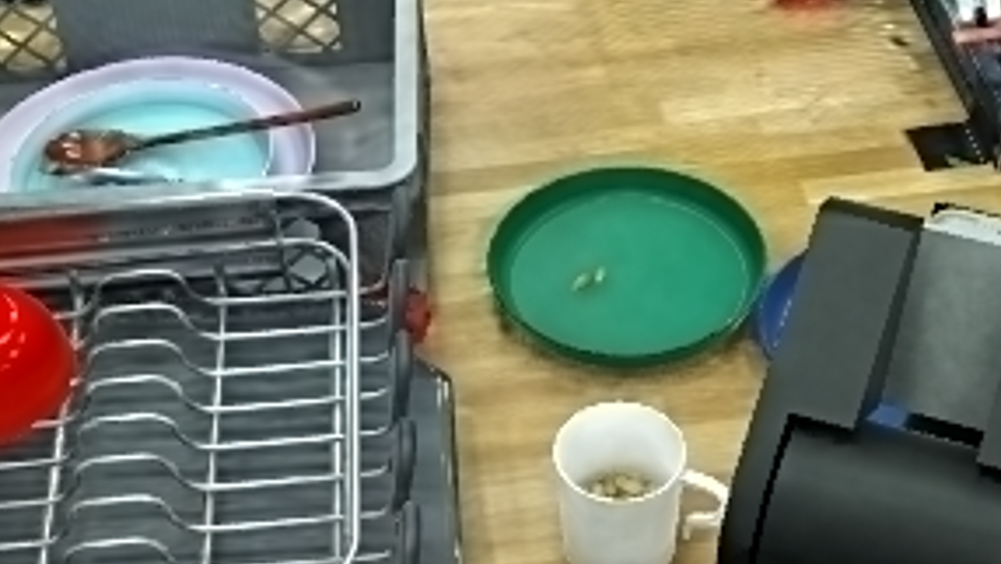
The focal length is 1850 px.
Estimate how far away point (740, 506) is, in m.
0.525
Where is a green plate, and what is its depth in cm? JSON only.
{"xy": [677, 282], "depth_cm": 122.7}
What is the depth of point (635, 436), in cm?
105.7
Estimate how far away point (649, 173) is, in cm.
128.1
